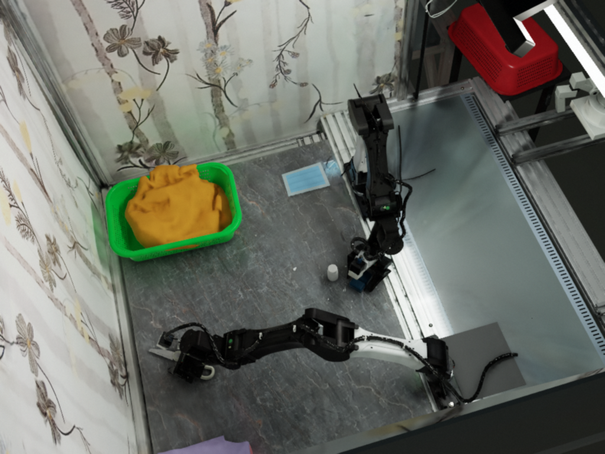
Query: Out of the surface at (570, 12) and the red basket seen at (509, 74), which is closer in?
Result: The surface at (570, 12).
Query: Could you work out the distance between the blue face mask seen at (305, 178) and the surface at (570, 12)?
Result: 1.11 meters.
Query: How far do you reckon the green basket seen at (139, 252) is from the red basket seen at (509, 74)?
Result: 1.28 meters.
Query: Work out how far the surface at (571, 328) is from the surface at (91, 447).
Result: 1.24 meters.
